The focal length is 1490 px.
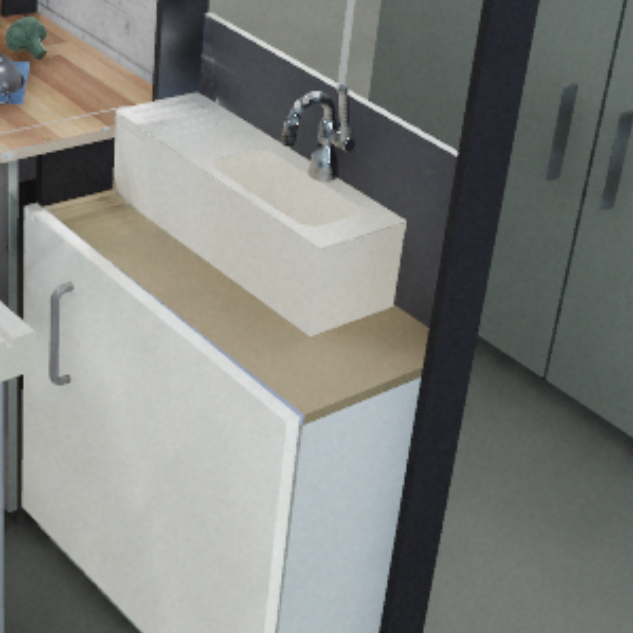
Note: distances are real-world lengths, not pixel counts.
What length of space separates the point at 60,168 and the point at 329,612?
553 mm

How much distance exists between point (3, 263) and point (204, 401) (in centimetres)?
34.9

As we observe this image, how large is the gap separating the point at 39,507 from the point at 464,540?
536mm

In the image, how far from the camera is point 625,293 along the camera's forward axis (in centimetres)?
200.1

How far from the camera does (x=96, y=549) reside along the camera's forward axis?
5.601 ft

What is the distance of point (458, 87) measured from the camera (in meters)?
2.14

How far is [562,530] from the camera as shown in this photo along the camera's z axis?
1.95 m

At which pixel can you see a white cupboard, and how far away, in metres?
[109,451], 1.619 metres

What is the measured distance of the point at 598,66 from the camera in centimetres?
192.9

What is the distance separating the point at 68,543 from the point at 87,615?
8.7 cm

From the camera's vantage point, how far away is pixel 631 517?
6.504 ft

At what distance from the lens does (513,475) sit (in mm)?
2036

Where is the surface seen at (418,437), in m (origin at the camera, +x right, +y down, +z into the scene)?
(0.100, 0.118, 1.463)

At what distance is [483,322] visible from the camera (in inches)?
88.06

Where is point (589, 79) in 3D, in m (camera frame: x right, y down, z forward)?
(0.361, -0.314, 1.946)
